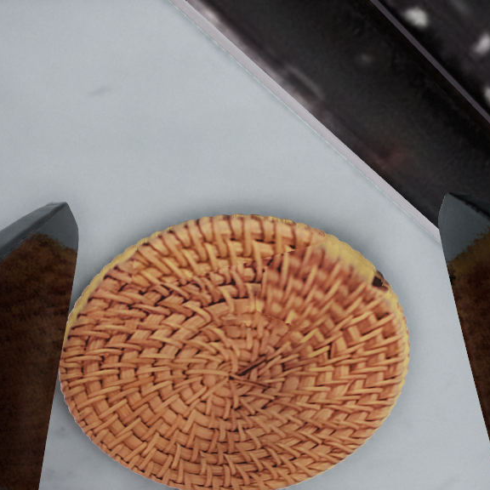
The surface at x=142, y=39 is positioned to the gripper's left.
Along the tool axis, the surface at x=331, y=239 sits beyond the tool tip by 0.7 cm.
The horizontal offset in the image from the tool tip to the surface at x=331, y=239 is 2.2 cm right.
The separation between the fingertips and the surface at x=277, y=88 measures 4.0 cm.
